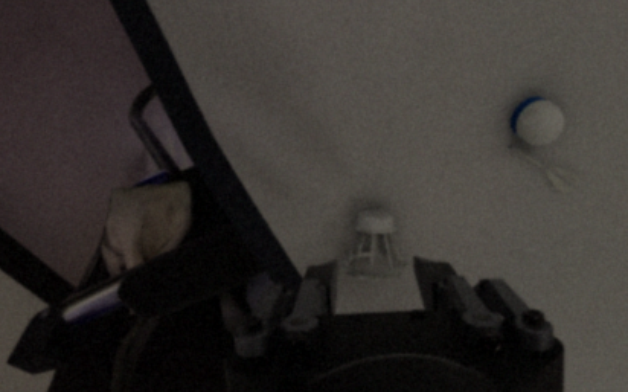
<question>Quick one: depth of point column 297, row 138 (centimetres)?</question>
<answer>24.6</answer>
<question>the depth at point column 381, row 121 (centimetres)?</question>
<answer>24.8</answer>
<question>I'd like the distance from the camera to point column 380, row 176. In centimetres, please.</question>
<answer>26.8</answer>
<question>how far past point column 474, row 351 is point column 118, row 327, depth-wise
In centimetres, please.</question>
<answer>37.3</answer>
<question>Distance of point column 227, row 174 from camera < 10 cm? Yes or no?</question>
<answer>no</answer>
